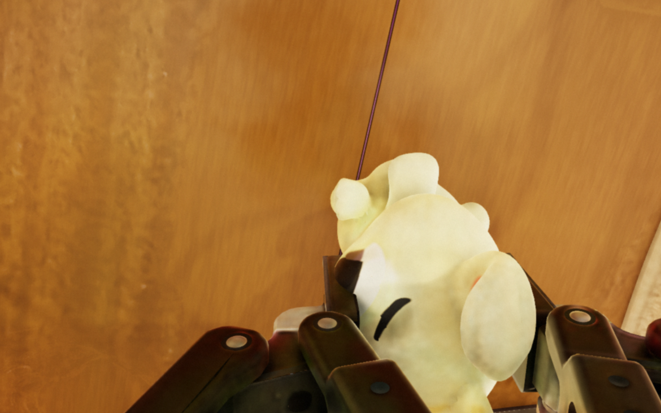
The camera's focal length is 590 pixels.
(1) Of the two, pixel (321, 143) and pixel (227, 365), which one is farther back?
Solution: pixel (321, 143)
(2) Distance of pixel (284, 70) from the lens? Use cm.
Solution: 23.8 cm
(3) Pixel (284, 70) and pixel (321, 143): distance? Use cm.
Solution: 3.3 cm
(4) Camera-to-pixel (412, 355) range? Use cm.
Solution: 13.1 cm
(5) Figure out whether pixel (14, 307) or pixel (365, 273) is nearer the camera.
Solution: pixel (365, 273)
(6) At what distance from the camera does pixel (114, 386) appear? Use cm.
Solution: 27.4 cm
